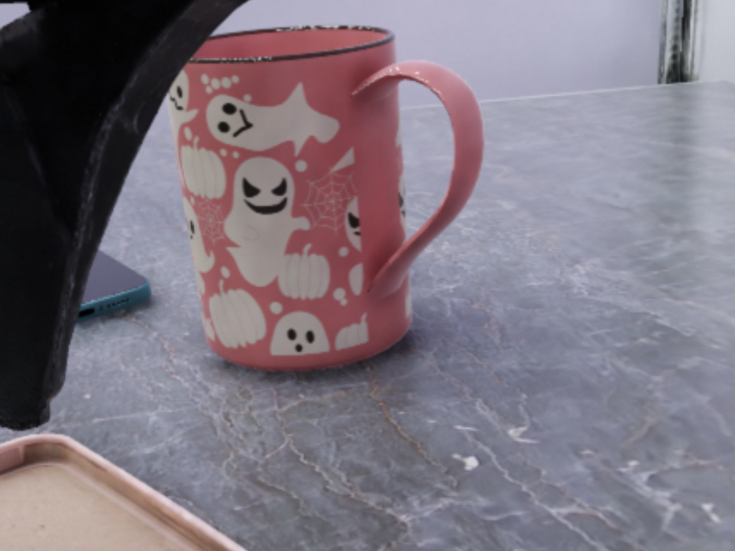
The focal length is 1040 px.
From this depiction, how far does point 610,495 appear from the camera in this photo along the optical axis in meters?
0.304

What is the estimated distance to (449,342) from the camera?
0.421 metres

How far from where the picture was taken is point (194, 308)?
48.1 centimetres

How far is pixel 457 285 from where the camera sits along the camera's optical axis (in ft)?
1.583

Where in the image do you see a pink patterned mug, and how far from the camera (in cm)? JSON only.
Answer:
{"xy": [318, 141], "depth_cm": 37.2}

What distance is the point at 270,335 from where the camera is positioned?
0.396 meters

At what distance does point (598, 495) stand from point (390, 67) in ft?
0.530

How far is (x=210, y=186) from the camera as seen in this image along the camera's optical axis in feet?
1.261

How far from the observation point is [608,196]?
0.603m

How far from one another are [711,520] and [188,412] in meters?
0.188

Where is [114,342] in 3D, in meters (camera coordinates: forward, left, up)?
(0.449, 0.107, -0.029)

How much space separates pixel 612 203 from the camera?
58.9 centimetres

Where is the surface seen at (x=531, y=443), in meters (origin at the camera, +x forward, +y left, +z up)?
(0.337, -0.054, -0.055)
